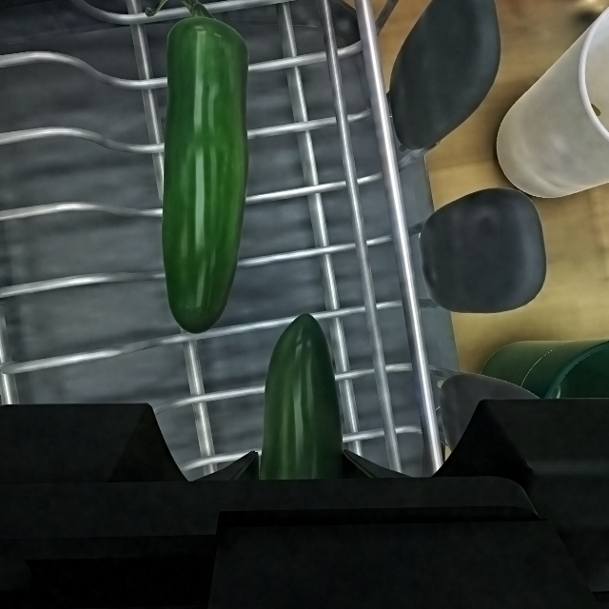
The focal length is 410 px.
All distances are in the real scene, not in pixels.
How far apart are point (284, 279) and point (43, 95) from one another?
160mm

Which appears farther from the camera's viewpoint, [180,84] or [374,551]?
[180,84]

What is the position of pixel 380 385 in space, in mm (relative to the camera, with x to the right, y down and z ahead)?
(30, 32, 161)

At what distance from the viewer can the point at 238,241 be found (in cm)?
17.6

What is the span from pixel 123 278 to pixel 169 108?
72 mm

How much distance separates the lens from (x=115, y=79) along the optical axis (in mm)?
185

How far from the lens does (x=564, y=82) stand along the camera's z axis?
0.577ft

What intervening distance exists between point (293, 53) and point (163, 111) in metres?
0.077

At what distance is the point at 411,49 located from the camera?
141mm

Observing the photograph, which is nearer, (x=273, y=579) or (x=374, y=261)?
(x=273, y=579)

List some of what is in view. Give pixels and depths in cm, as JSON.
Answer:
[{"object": "thick green vegetable", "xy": [214, 127], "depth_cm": 15.8}, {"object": "small dark green vegetable", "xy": [305, 435], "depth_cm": 13.2}]

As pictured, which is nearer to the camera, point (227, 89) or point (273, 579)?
point (273, 579)

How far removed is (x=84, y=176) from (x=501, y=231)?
0.677 feet

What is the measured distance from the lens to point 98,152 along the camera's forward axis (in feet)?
0.710

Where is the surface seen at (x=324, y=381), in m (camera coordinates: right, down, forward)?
(0.007, 0.026, 0.138)

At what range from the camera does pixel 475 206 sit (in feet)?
0.402

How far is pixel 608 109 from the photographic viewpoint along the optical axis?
232 millimetres

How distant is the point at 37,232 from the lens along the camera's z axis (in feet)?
0.703
